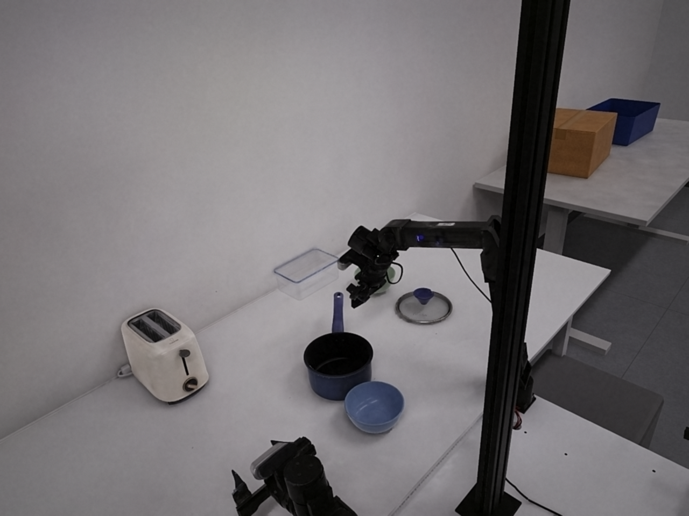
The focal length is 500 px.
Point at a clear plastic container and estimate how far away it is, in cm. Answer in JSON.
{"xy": [322, 267], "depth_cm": 163.1}
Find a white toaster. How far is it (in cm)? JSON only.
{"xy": [149, 331], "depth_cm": 128.8}
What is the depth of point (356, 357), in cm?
132.8
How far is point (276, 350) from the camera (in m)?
1.40
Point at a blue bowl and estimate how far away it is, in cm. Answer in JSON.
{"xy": [376, 402], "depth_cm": 118.6}
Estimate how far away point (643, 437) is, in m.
1.52
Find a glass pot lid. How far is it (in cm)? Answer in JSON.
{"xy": [435, 307], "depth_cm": 149.3}
